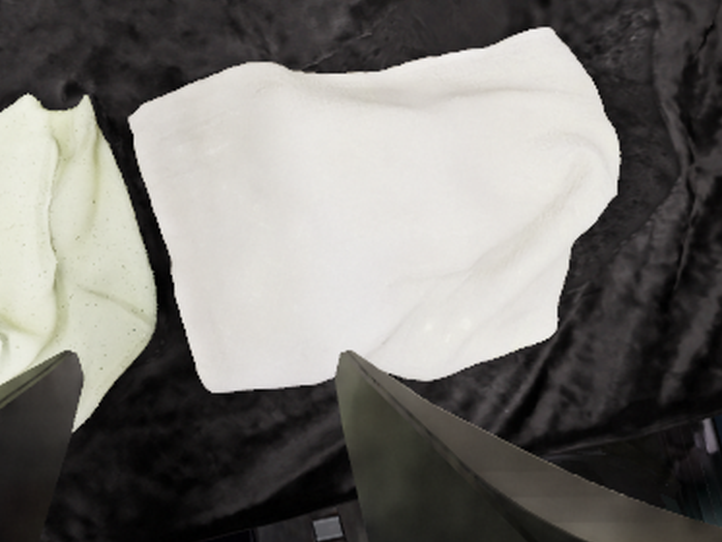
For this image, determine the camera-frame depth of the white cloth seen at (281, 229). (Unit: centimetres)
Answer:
The white cloth seen at (281, 229) sits 29.3 cm from the camera.
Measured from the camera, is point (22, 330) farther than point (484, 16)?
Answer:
No
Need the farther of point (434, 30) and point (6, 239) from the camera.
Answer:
Checking point (434, 30) against point (6, 239), the farther from the camera turns out to be point (434, 30).
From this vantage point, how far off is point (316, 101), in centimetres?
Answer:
The estimated depth of point (316, 101) from the camera is 28.4 cm.
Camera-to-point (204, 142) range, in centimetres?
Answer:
Measured from the camera, point (204, 142) is 28.6 cm away.
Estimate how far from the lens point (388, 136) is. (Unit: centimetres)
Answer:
The distance from the camera to point (388, 136) is 28.8 cm.
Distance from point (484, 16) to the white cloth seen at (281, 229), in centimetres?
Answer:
Taking depth into account, the white cloth seen at (281, 229) and point (484, 16) are 17.9 cm apart.
